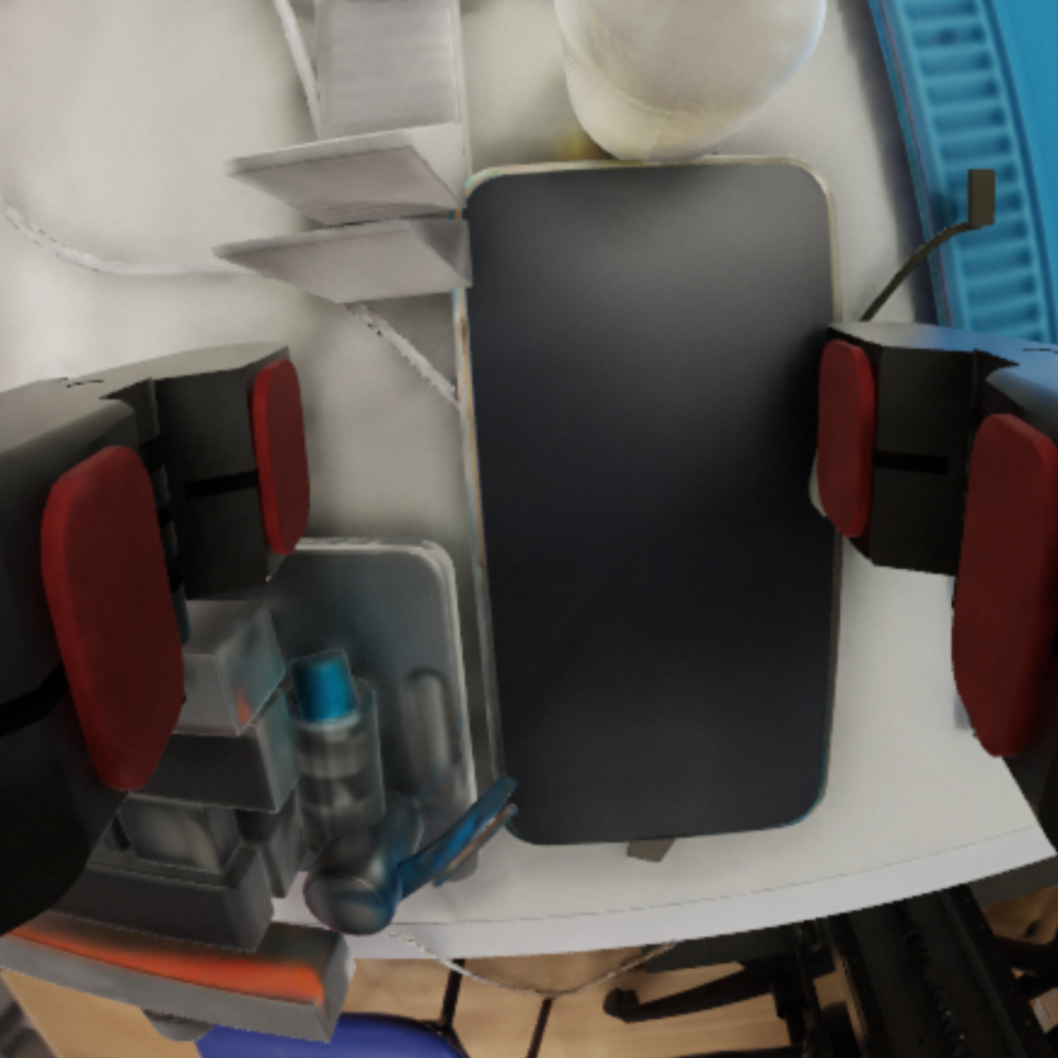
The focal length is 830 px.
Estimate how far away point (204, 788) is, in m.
0.148
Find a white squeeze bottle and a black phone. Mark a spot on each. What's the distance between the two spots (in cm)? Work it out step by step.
White squeeze bottle: at (650, 76), depth ≈ 10.6 cm
Black phone: at (591, 274), depth ≈ 17.1 cm
Gap across the image ≈ 1.6 cm
Depth gap = 17.1 − 10.6 = 6.5 cm
Straight-line distance = √(gap across the image² + depth gap²) = √(1.6² + 6.5²) = 6.7 cm
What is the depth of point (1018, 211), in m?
0.159
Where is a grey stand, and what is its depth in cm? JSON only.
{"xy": [383, 187], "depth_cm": 14.4}
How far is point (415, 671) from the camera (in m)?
0.195
